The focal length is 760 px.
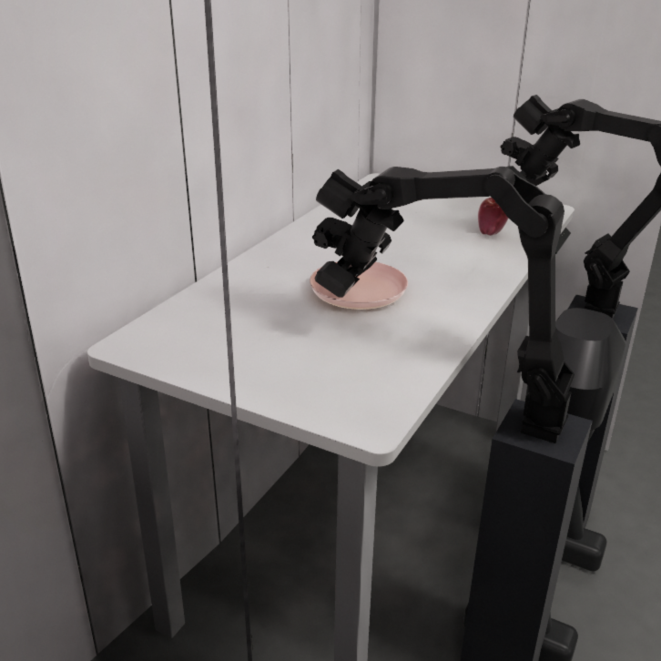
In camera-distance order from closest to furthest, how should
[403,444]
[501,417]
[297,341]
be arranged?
[403,444] < [297,341] < [501,417]

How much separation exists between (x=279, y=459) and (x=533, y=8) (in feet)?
4.440

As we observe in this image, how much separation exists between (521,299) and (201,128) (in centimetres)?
104.4

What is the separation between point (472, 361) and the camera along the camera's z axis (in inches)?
93.94

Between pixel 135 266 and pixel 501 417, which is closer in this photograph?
pixel 135 266

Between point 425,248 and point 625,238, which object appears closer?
point 625,238

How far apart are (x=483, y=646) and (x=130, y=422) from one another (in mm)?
842

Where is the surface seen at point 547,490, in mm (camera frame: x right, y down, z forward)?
(372, 274, 1310)

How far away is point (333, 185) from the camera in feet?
4.257

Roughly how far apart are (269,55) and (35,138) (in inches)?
25.23

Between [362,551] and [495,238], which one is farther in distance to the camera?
[495,238]

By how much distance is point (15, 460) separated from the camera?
1.319 metres

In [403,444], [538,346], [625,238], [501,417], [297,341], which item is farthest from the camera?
[501,417]

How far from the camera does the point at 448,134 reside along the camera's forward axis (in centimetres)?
210.3

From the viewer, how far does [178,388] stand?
1.253m

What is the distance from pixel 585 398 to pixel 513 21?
1.017m

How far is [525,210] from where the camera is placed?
1143 mm

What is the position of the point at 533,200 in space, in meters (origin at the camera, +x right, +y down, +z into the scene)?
(0.314, -0.200, 1.177)

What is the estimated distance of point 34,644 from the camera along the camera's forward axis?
4.877 feet

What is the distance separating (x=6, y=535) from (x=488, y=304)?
100.2 cm

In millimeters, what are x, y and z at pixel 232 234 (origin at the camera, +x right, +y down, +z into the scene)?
(-217, -213, 1677)

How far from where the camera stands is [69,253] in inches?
50.95

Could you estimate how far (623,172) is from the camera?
1.947 meters
